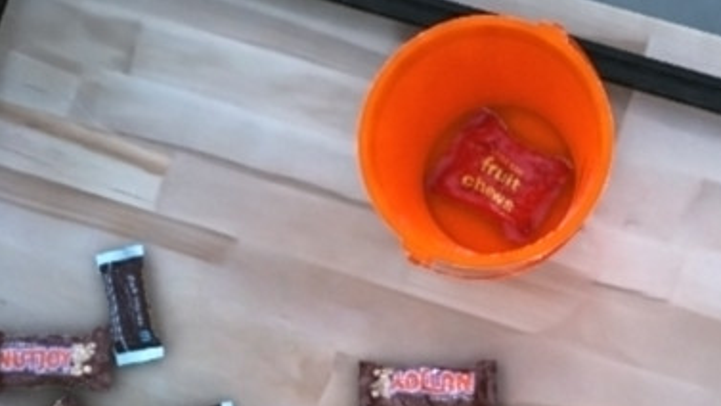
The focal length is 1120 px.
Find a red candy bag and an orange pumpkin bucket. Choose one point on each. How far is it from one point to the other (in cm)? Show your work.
Red candy bag: pixel (488, 188), depth ≈ 75.1 cm
Orange pumpkin bucket: pixel (546, 113), depth ≈ 76.0 cm
Gap in the image plane ≈ 6.5 cm
Depth gap = 76.0 - 75.1 = 0.9 cm
Total distance = √(gap in the image plane² + depth gap²) = √(6.5² + 0.9²) = 6.6 cm
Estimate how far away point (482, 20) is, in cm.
66.1
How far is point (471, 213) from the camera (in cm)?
76.9
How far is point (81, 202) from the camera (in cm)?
79.7
